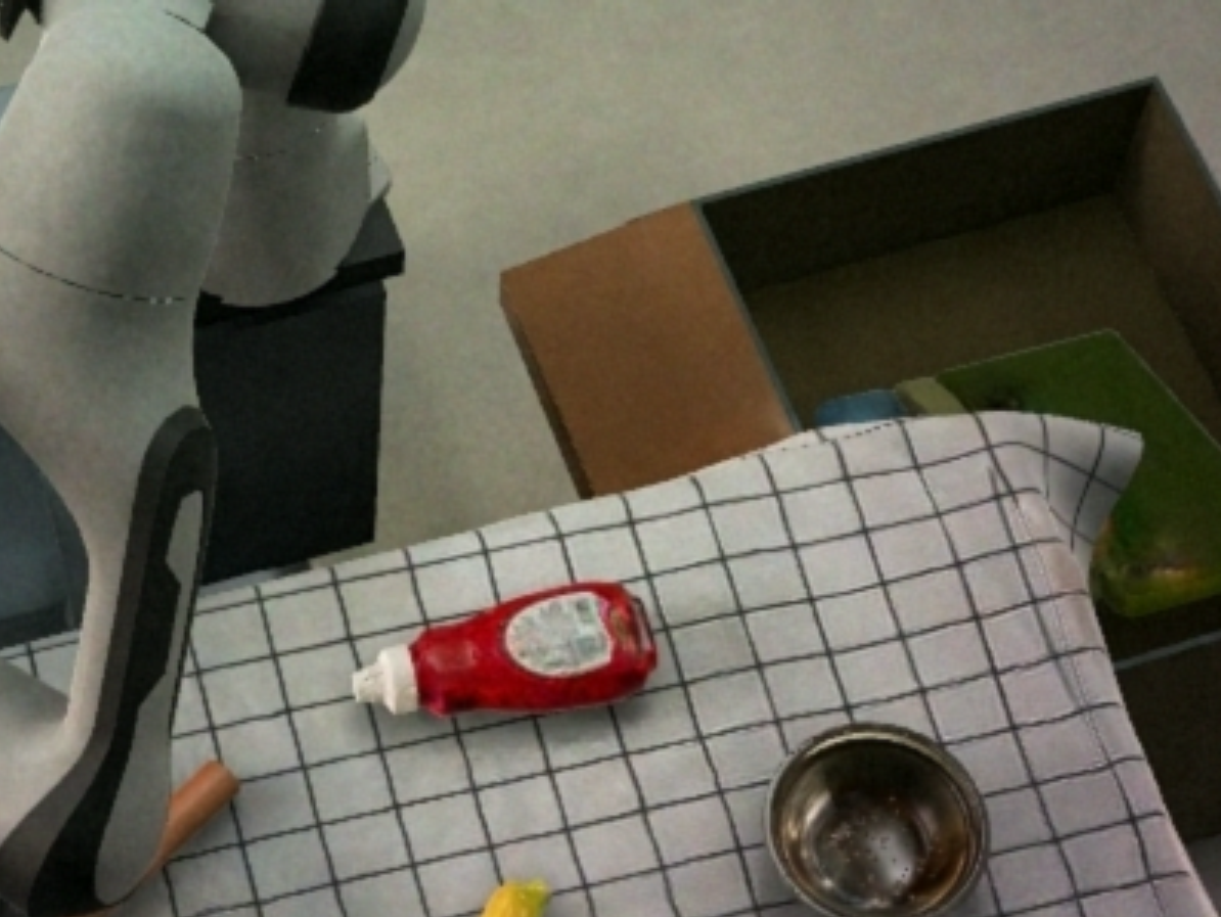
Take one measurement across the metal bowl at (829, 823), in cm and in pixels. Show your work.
True size ≈ 13.4 cm
Opposite edges: (773, 776), (981, 880)
Size in pixels = √((981 − 773)² + (880 − 776)²) = 233 px
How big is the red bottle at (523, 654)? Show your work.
True size ≈ 14.5 cm
Opposite edges: (414, 673), (652, 633)
Size in pixels = √((652 − 414)² + (673 − 633)²) = 241 px
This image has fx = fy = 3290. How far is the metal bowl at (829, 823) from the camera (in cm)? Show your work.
Distance from the camera = focal length × true size / size in pixels = 3290 × 13.4 / 233 = 189.2 cm
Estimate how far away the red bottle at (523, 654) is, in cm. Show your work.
Distance from the camera = focal length × true size / size in pixels = 3290 × 14.5 / 241 = 197.9 cm
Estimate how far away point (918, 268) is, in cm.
269.1
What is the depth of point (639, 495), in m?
2.063
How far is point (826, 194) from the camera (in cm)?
258.1
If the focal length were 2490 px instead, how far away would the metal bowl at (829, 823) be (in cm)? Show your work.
Distance from the camera = focal length × true size / size in pixels = 2490 × 13.4 / 233 = 143.2 cm
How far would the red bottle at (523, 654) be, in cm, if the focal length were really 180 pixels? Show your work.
Distance from the camera = focal length × true size / size in pixels = 180 × 14.5 / 241 = 10.8 cm
